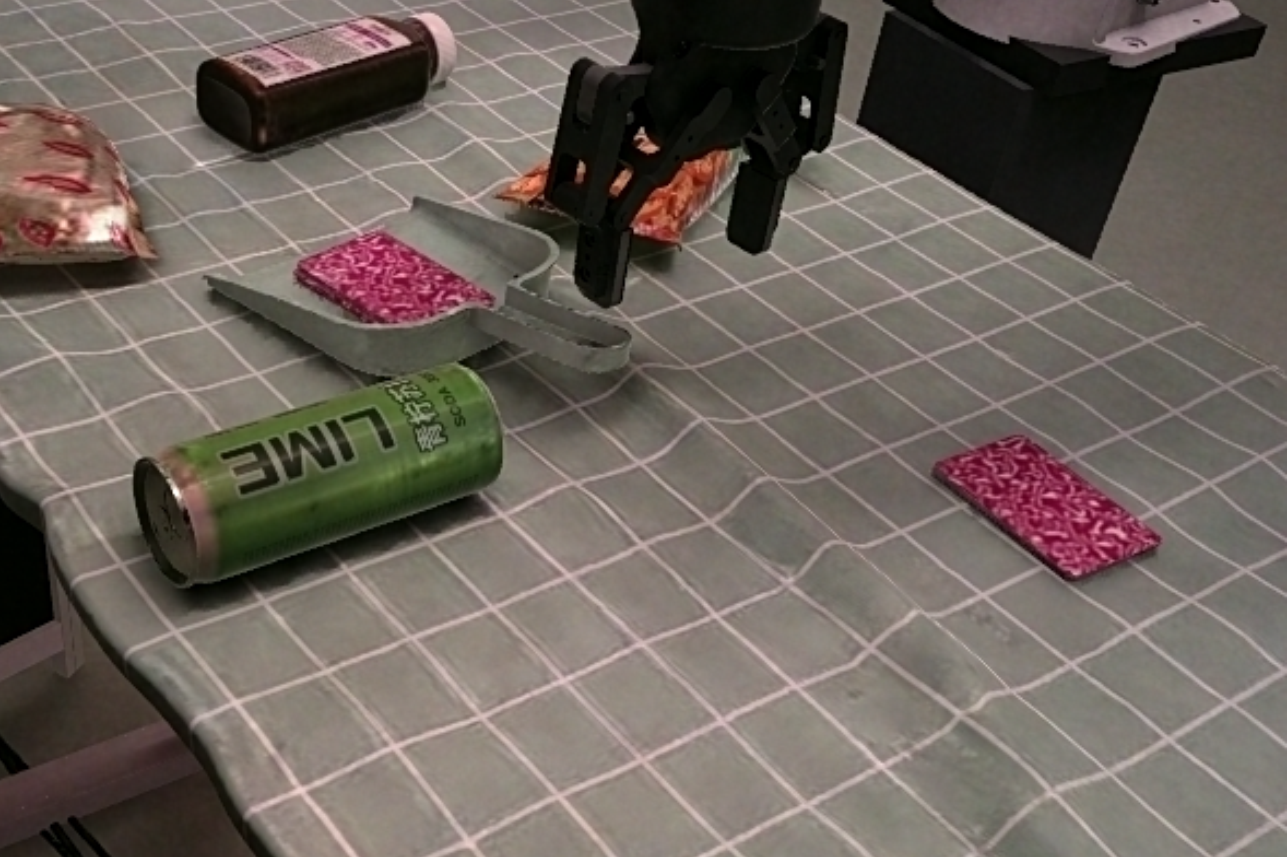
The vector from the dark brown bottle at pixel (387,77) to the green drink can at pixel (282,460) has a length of 41 centimetres.
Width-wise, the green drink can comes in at 5 centimetres.
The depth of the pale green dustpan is 82 centimetres.
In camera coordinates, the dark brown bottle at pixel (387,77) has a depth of 93 centimetres.
